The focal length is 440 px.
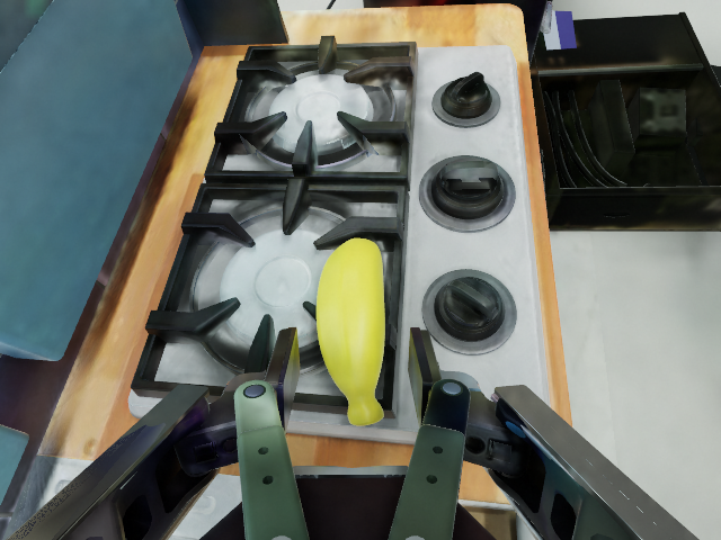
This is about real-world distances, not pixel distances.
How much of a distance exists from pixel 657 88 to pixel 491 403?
1.14m

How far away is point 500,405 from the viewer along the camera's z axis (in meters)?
0.13

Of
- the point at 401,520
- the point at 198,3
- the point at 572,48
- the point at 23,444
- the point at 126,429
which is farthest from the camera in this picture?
the point at 572,48

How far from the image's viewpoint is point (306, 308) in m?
0.23

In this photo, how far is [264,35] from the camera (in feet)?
1.27

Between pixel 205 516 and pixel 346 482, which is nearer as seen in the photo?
pixel 346 482

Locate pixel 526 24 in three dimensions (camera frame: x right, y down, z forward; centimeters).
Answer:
(21.2, -31.3, 55.9)

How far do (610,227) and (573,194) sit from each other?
0.15 m

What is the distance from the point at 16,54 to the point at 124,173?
0.276 feet

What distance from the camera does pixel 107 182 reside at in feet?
0.78

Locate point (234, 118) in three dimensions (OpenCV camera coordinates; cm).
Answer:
(-9.2, -11.1, 32.3)

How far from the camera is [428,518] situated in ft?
0.29

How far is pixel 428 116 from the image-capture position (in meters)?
0.31

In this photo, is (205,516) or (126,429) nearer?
(205,516)

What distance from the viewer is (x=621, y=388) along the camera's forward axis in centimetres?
76.1

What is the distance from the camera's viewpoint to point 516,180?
0.906 feet

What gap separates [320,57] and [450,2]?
348mm
